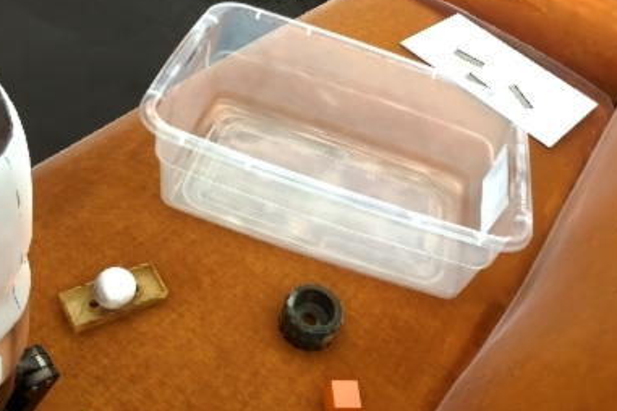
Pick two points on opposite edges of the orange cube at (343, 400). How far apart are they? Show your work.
Actual size ≈ 3.4 cm
Edges: (323, 400), (361, 400)
Size in the image = 361 - 323 = 38 px
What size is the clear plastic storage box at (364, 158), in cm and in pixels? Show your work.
Actual size ≈ 40.2 cm
Edges: (149, 87), (532, 215)
Size in the image = √((532 - 149)² + (215 - 87)²) = 404 px
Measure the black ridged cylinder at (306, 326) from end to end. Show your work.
Actual size ≈ 6.4 cm
Edges: (297, 349), (323, 287)
Size in the image = √((323 - 297)² + (349 - 287)²) = 67 px
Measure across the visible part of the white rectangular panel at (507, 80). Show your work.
Actual size ≈ 29.6 cm
Edges: (430, 27), (573, 126)
Size in the image = √((573 - 430)² + (126 - 27)²) = 174 px
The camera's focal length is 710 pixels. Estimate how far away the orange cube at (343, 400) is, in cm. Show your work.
Depth = focal length · actual size / size in the image = 710 · 3.4 / 38 = 63.5 cm
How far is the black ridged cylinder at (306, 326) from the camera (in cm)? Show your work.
Depth = focal length · actual size / size in the image = 710 · 6.4 / 67 = 67.8 cm
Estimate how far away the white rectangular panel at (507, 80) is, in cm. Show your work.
Depth = focal length · actual size / size in the image = 710 · 29.6 / 174 = 120.8 cm
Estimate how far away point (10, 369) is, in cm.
37.0
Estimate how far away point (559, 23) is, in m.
1.297
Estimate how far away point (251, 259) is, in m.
0.744
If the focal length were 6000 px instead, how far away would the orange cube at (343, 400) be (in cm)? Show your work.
Depth = focal length · actual size / size in the image = 6000 · 3.4 / 38 = 536.8 cm
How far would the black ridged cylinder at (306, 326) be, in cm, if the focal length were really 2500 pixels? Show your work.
Depth = focal length · actual size / size in the image = 2500 · 6.4 / 67 = 238.8 cm
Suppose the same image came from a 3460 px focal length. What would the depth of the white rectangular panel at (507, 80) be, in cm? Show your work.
Depth = focal length · actual size / size in the image = 3460 · 29.6 / 174 = 588.6 cm
